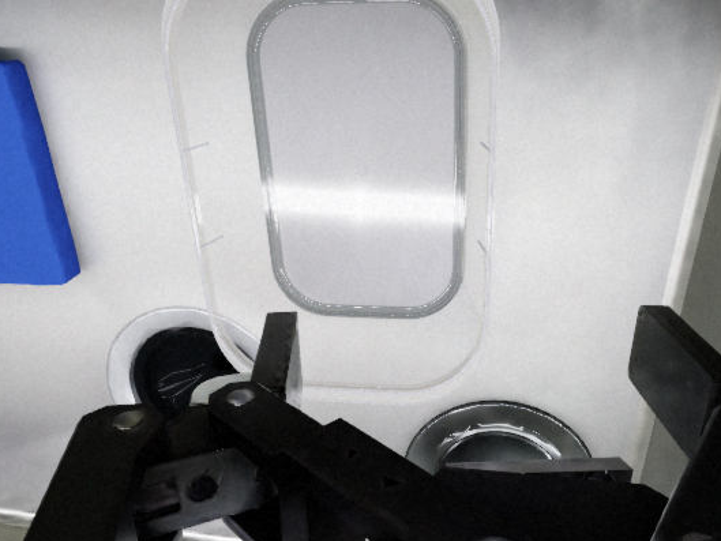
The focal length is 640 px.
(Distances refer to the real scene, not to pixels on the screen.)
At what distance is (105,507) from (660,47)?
0.915 ft

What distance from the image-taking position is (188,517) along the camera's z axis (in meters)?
0.11

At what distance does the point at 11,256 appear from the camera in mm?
359

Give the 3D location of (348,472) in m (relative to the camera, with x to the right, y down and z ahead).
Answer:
(-0.002, 0.029, 0.088)

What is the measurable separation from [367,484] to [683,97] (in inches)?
10.30

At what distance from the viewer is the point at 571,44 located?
0.28 meters

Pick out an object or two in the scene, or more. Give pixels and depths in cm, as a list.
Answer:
- blue sponge (11,191): 34.3 cm
- clear container (296,165): 32.4 cm

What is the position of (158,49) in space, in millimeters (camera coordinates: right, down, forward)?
(-95, -103, 320)

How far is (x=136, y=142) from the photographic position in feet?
1.12

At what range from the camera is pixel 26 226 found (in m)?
0.35

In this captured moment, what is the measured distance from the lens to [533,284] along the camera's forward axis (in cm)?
32.6

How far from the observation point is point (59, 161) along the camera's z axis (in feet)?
1.16

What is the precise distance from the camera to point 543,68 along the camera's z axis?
288 mm
